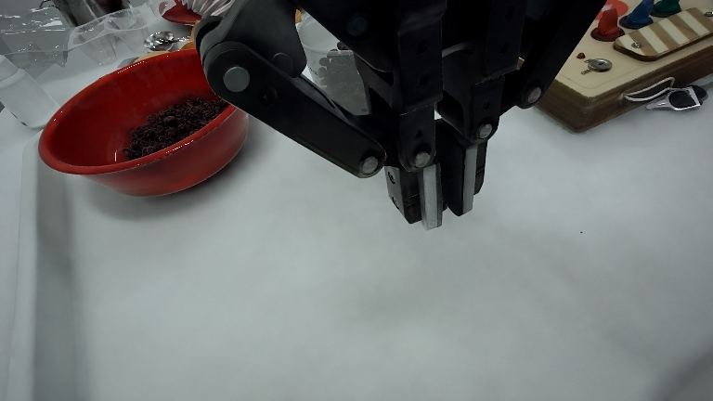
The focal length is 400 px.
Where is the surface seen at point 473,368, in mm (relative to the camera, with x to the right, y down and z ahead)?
(56, 80, 189)

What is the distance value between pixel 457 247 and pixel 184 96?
29.1cm

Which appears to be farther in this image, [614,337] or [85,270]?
[85,270]

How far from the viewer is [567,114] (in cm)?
28.1

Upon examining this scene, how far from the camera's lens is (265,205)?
28.8cm

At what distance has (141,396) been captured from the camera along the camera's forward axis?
20.7 cm

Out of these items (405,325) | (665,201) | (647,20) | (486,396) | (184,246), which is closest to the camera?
(486,396)

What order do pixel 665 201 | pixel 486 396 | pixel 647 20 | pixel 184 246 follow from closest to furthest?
1. pixel 486 396
2. pixel 665 201
3. pixel 184 246
4. pixel 647 20

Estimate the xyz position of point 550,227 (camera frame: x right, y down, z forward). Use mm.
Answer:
(114, 16, 234)

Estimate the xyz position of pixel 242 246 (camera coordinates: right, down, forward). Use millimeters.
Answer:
(-76, 31, 265)

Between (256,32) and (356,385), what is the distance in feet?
0.541

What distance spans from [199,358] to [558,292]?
0.636 ft

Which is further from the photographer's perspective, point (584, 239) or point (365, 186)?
point (365, 186)

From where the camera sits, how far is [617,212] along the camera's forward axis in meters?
0.234

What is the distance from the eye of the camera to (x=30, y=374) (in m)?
0.198

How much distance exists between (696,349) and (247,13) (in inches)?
8.89

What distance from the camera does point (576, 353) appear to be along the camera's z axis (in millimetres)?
186

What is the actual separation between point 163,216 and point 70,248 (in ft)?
0.220

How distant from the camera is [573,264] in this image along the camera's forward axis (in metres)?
0.217

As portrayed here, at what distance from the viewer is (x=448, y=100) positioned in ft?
0.463

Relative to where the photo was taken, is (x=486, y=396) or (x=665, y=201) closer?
(x=486, y=396)

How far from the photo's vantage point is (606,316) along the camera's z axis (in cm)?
19.5

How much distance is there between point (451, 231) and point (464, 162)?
0.358ft
